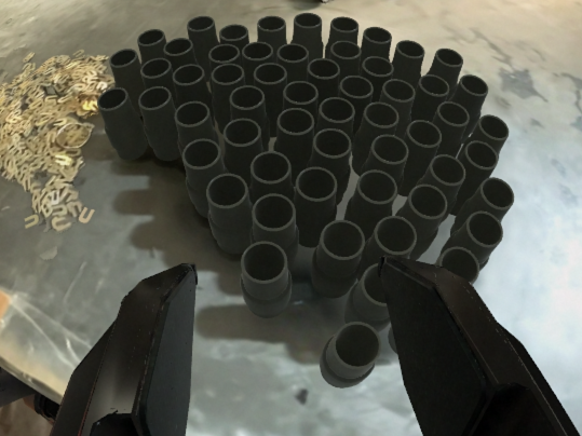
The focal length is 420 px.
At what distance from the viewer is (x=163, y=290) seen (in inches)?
2.89

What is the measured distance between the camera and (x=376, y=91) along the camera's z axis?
0.872 ft

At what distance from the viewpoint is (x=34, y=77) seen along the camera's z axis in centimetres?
32.2

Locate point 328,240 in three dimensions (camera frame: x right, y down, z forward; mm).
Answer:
(19, 11, 212)

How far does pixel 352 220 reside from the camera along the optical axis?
226 millimetres

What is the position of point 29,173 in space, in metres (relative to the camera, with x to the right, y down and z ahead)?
(-0.190, -0.032, 0.267)

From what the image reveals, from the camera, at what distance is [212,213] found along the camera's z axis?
214mm

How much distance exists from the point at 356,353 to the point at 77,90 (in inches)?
11.44

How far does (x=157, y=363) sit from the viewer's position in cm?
5.8

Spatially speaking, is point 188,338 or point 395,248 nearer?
point 188,338

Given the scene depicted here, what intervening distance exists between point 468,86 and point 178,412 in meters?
0.275

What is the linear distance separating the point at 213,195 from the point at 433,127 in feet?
0.431

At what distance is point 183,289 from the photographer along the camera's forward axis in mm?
82

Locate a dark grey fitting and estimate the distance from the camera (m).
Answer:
(346, 366), 0.165 m

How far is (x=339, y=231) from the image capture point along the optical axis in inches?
8.17

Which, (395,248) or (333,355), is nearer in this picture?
(333,355)

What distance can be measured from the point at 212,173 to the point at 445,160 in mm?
128

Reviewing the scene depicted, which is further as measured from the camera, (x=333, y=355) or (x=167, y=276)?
(x=333, y=355)
